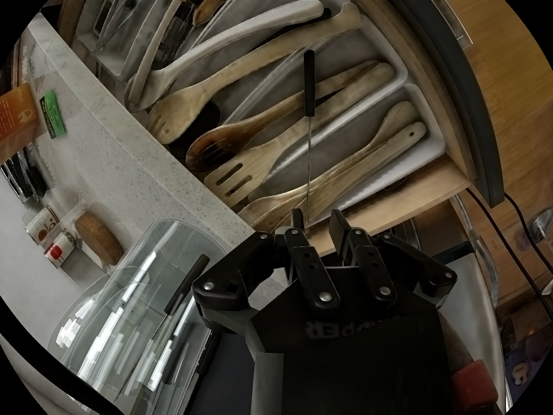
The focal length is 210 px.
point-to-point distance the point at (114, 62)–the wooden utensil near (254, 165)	307 millimeters.
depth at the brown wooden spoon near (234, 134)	252 millimeters.
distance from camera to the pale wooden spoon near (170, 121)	251 millimeters.
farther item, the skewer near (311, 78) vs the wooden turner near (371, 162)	The wooden turner.
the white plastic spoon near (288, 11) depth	139 millimeters.
